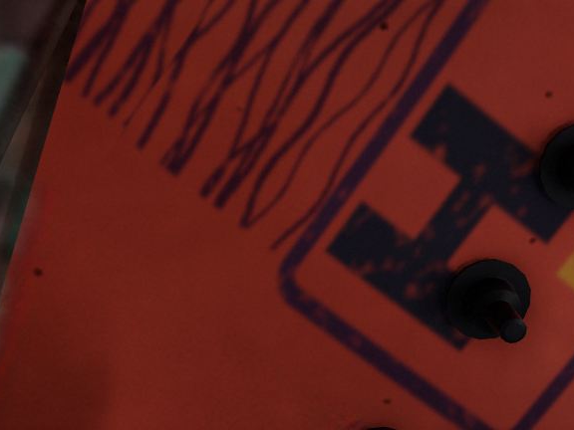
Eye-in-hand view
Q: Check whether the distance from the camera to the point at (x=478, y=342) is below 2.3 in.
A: no
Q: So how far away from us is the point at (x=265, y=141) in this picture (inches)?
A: 5.0
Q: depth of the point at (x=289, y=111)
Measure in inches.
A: 5.0
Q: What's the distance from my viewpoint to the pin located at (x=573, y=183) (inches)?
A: 5.1
